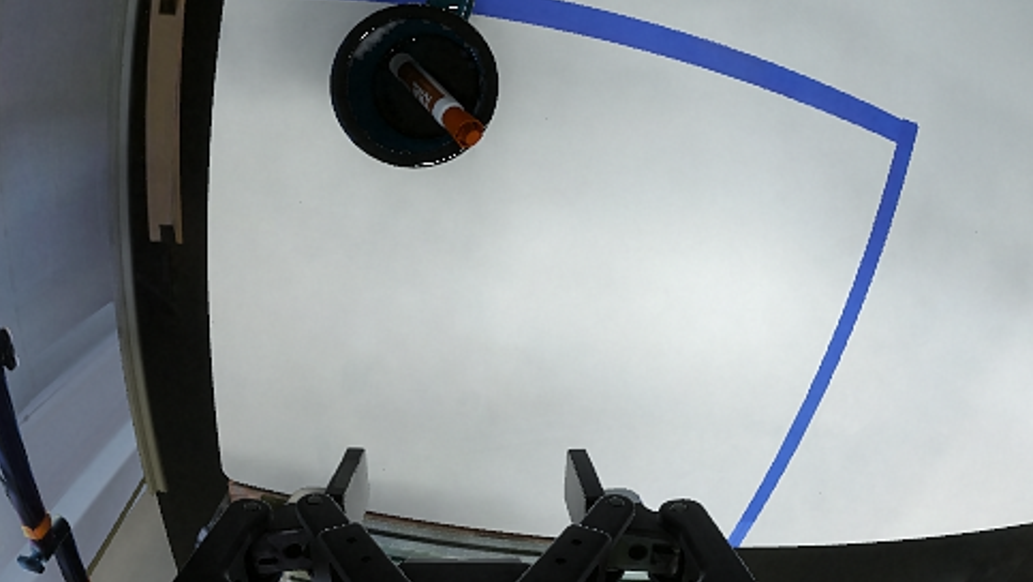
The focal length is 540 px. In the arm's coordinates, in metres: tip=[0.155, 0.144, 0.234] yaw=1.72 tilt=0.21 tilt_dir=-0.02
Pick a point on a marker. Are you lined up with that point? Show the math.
Marker: at (407, 67)
Where the gripper would land: (481, 255)
Error right in the picture ≈ -0.049 m
Error up in the picture ≈ 0.151 m
Picture right, in the arm's axes = (cos(yaw), sin(yaw)) = (cos(1.72), sin(1.72)) = (-0.149, 0.989)
Picture up, in the arm's axes = (-sin(yaw), cos(yaw)) = (-0.989, -0.149)
Move = error right × picture right + error up × picture up = -0.049 × (-0.149, 0.989) + 0.151 × (-0.989, -0.149) = (-0.142, -0.071) m
Goal = tip + move = (0.155, 0.144) + (-0.142, -0.071) = (0.013, 0.073) m
Length of the move = √((-0.142)² + (-0.071)²) = 0.159 m
Lined up (within 0.02 m)? 0.159 ≥ 0.02, so no
